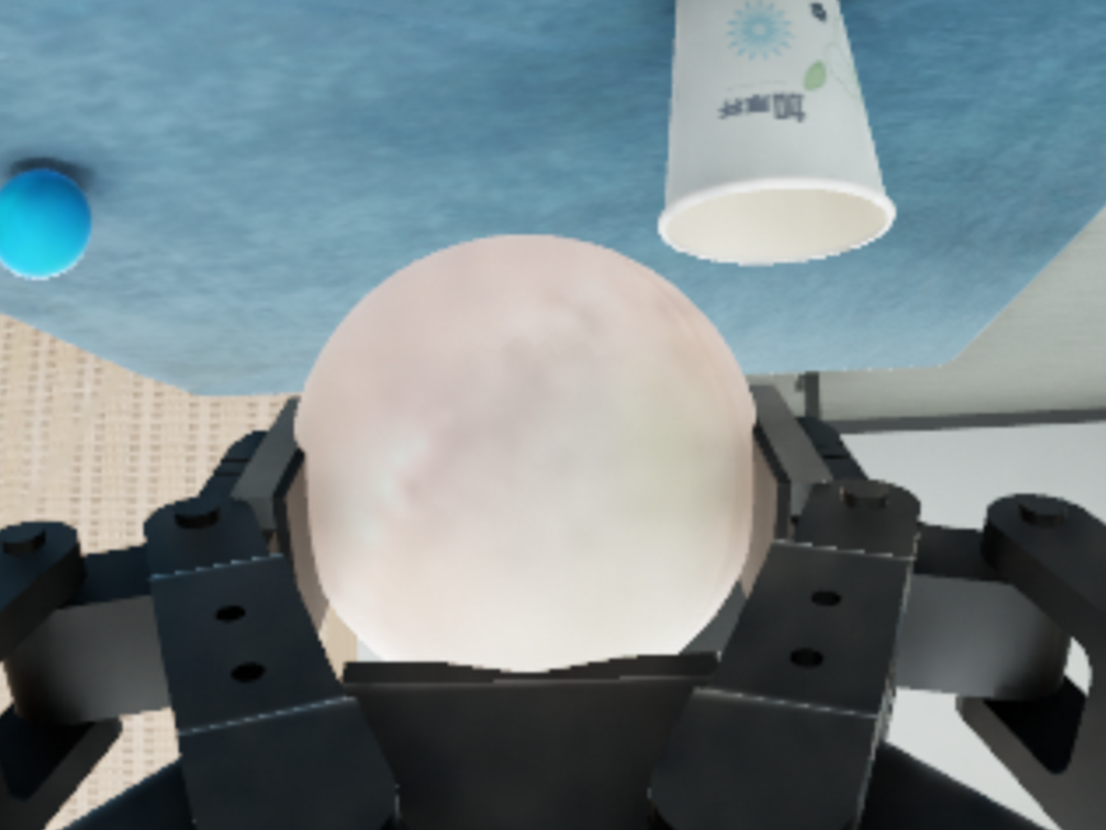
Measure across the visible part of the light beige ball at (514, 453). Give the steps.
Actual span ~ 5.3 cm
Opposite edges: (305, 453), (752, 453)
Apparent span = 752 - 305 = 447 px
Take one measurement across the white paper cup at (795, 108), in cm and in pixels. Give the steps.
Actual span ~ 5.8 cm
Opposite edges: (672, 108), (864, 108)
Apparent span = 864 - 672 = 192 px
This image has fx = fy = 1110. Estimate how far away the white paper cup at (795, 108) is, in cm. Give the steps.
Distance = focal length * actual span / apparent span = 1110 * 5.8 / 192 = 33.5 cm
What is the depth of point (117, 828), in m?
0.068
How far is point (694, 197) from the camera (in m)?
0.310
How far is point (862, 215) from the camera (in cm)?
34.7
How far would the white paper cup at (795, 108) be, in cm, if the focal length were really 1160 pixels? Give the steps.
Distance = focal length * actual span / apparent span = 1160 * 5.8 / 192 = 35.0 cm
